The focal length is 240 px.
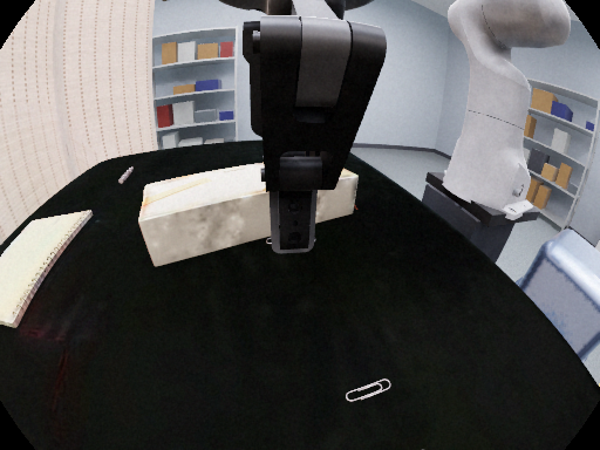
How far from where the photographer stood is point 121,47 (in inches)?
24.32

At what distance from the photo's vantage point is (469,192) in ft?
1.014

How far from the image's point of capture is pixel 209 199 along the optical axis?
193 millimetres

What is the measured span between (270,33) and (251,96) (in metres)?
0.046

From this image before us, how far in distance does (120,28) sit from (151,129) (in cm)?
54.9

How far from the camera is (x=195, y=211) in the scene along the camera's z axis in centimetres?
18.2

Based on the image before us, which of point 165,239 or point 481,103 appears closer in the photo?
point 165,239

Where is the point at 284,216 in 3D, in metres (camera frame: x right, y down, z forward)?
(-0.007, -0.004, 0.105)

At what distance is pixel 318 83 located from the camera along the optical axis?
0.043 meters

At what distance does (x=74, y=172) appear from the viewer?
2.013 feet

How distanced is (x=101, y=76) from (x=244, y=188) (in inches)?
39.95

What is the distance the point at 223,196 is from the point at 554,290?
1.605 ft

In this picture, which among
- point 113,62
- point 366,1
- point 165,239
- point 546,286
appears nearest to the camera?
point 366,1

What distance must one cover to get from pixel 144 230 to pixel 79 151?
904 millimetres

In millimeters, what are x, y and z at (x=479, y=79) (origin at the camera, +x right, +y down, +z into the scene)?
(273, -222, 242)

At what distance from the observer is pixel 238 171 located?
256mm

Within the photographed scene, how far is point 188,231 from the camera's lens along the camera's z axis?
187 mm

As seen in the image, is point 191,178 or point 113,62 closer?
point 191,178

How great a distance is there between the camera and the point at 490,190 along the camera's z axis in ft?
0.933

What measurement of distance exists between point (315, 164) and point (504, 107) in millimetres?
361

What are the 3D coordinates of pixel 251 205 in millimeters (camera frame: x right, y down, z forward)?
(-43, -17, 208)

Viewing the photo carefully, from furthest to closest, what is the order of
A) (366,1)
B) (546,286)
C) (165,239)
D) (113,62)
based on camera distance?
(113,62)
(546,286)
(165,239)
(366,1)
